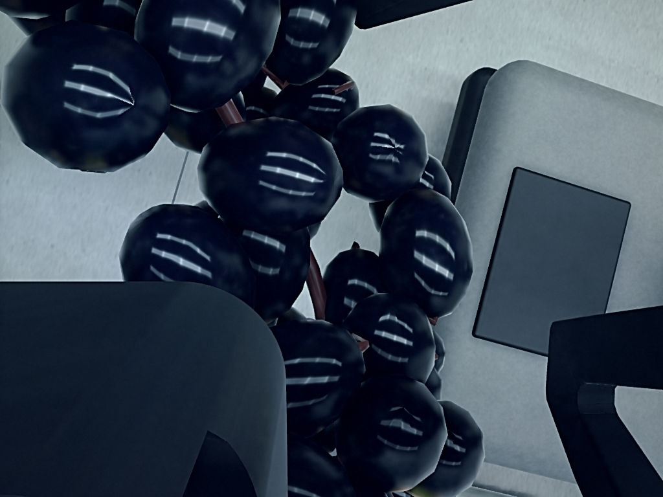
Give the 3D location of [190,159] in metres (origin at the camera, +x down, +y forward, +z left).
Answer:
(-0.119, 0.900, 0.189)

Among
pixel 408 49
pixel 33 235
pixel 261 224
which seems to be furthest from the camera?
pixel 408 49

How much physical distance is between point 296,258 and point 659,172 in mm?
790

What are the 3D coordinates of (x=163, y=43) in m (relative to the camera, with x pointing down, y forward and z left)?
(-0.026, 0.084, 0.021)

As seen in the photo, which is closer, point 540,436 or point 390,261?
point 390,261

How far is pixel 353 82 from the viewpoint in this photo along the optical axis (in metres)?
0.151

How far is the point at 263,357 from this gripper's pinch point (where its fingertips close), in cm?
8.5

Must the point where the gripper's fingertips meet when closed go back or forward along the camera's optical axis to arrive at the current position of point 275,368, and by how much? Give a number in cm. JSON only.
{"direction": "back", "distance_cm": 8.2}

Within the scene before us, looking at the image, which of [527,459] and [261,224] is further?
[527,459]

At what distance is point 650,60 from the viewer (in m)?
1.020

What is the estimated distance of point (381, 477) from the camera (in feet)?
0.342

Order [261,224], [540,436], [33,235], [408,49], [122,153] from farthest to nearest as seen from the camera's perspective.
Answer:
[408,49], [33,235], [540,436], [261,224], [122,153]

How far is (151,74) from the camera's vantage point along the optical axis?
3.07 inches

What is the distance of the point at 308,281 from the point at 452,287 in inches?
1.16

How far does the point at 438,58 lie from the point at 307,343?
922 mm

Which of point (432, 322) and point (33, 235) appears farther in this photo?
point (33, 235)

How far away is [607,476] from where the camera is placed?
0.094 metres

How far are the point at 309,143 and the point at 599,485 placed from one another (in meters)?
0.064

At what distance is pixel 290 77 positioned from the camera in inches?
4.95

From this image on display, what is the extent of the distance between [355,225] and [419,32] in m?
0.293

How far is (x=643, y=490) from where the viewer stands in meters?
0.091

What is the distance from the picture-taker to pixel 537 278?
757 millimetres

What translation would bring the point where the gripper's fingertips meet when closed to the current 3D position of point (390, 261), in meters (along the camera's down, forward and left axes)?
(-0.017, 0.011, -0.018)

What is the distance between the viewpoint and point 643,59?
3.340 feet

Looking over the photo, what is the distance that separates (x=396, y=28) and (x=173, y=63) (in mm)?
924

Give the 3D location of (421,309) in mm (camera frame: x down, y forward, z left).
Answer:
(11, 122, -16)

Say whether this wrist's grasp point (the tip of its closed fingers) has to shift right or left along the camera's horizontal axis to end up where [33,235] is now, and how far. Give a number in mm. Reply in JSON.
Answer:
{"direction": "left", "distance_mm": 377}
